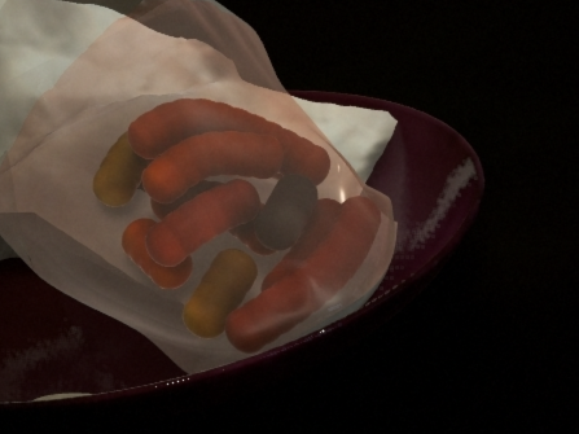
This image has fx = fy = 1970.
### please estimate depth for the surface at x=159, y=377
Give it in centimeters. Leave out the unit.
49.2

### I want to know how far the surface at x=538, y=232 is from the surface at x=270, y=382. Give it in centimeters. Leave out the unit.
11.1

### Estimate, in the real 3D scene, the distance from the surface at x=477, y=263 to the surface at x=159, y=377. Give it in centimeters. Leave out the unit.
9.3

